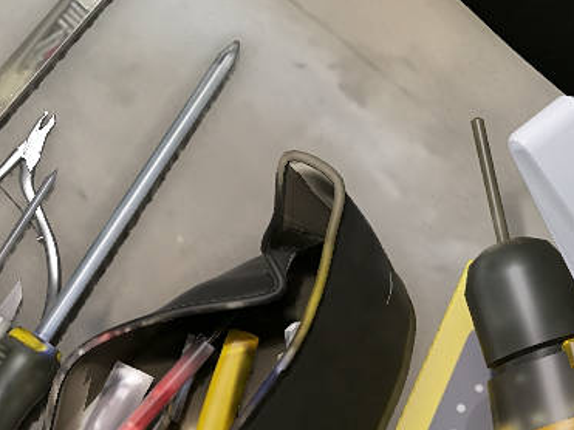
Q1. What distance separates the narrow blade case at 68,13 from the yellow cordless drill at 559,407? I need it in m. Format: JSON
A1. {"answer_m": 0.27}

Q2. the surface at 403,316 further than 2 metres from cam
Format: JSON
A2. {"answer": false}

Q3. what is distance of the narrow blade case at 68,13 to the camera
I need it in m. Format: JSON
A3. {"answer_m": 1.55}

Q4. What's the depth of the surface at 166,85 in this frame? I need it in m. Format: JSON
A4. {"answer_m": 1.56}

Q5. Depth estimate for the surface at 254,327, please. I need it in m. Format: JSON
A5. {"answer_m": 1.54}

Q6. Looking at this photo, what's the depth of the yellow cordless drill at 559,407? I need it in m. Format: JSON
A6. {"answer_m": 1.44}

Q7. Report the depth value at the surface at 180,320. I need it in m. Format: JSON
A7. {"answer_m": 1.54}

